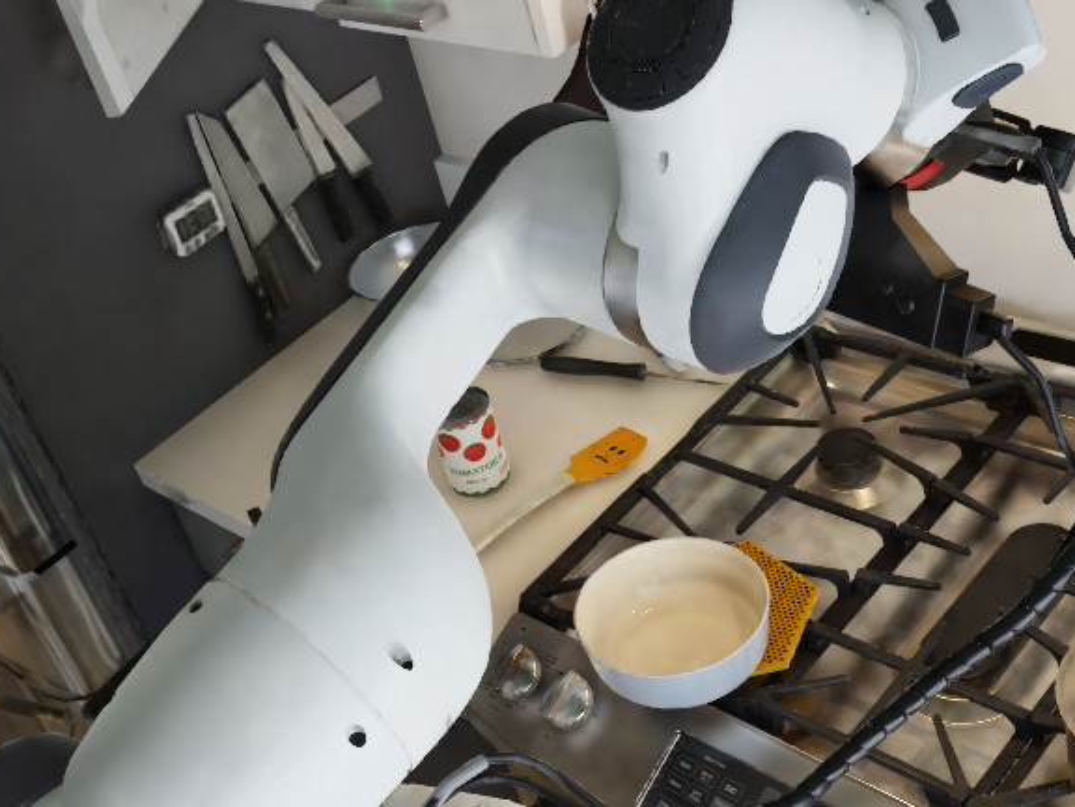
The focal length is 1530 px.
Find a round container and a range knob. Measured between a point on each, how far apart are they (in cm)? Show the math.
Round container: pixel (704, 636), depth ≈ 144.2 cm
Range knob: pixel (566, 708), depth ≈ 145.5 cm
Offset in the image plane ≈ 14.7 cm
Depth offset = 145.5 - 144.2 = 1.3 cm
Distance = sqrt(offset in the image plane^2 + depth offset^2) = sqrt(14.7^2 + 1.3^2) = 14.8 cm
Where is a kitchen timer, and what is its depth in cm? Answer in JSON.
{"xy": [198, 213], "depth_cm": 197.5}
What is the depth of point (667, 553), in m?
1.475
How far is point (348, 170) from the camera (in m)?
2.150
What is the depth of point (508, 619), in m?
1.614
